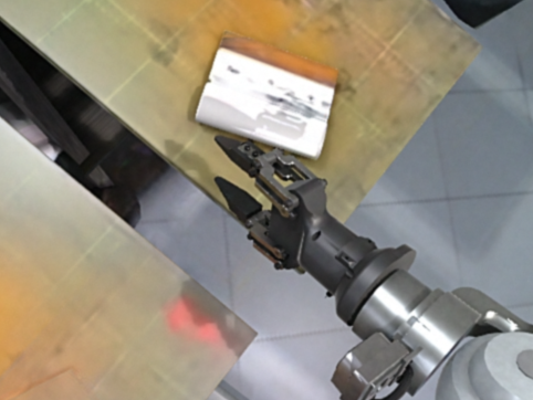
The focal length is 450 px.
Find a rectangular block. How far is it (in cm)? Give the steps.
Location: (248, 98)
Opposite edges: (210, 75), (328, 114)
Span in the image = √((328 − 210)² + (114 − 75)²) = 124 px
True span ≈ 14.6 cm
Depth = focal length × true span / span in the image = 450 × 14.6 / 124 = 53.0 cm
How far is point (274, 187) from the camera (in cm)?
34.5
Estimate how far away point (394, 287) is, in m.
0.312
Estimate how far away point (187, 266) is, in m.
1.403
